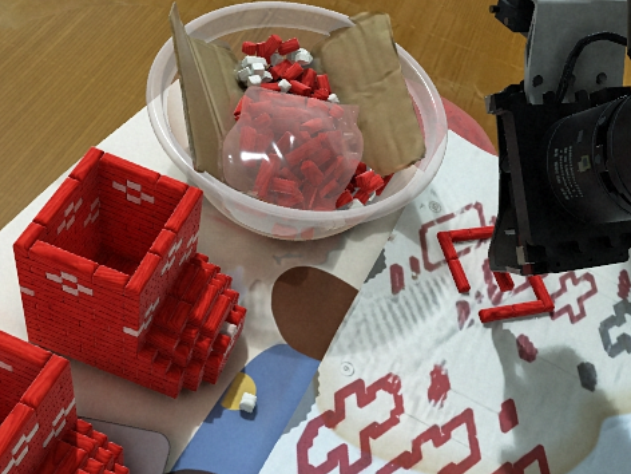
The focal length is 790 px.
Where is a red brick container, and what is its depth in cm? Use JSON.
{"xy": [100, 300], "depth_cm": 37.6}
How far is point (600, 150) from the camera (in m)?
0.35
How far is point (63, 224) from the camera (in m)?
0.39
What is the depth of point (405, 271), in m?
0.52
